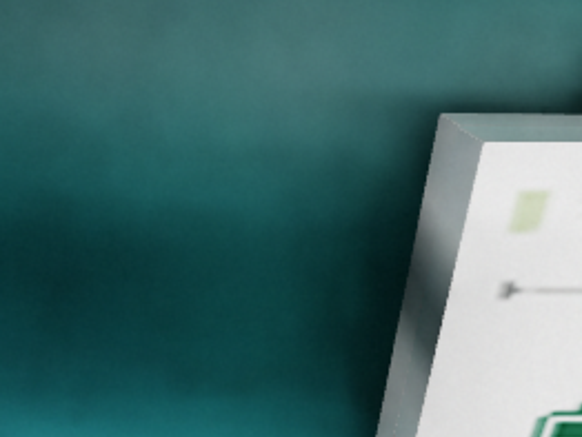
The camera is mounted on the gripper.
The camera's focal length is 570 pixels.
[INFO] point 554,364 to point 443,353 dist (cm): 2.5
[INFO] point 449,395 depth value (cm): 13.1
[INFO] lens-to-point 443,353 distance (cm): 12.6
